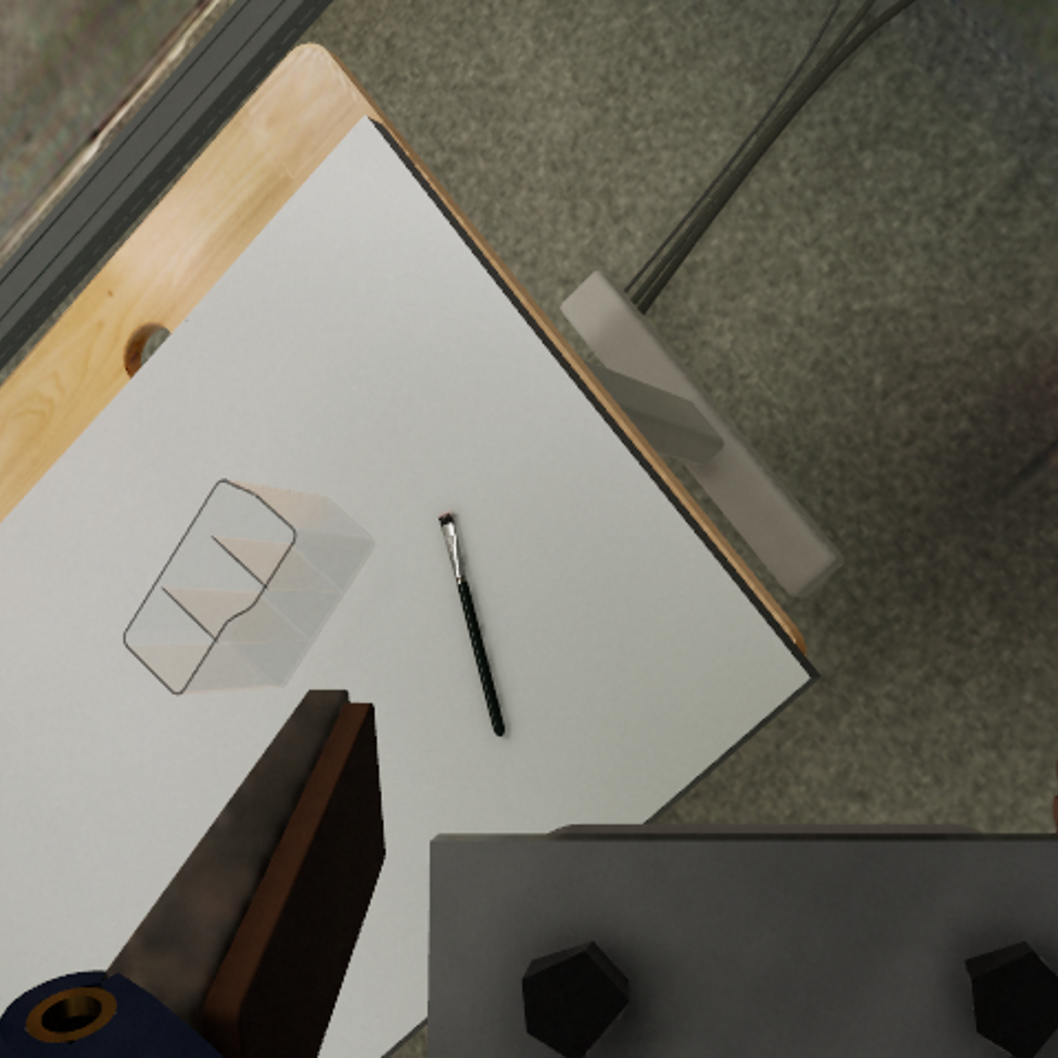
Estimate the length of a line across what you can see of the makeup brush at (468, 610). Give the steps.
True size ≈ 15.0 cm
Opposite edges: (444, 511), (500, 735)
Size in the image = √((500 - 444)² + (735 - 511)²) = 231 px
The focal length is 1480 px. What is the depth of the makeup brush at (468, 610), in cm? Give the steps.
Distance = focal length · true size / size in the image = 1480 · 15.0 / 231 = 96.1 cm
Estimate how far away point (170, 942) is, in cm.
11.9
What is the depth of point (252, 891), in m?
0.127
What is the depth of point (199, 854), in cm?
13.2
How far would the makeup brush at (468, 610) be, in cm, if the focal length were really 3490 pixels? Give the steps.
Distance = focal length · true size / size in the image = 3490 · 15.0 / 231 = 226.6 cm
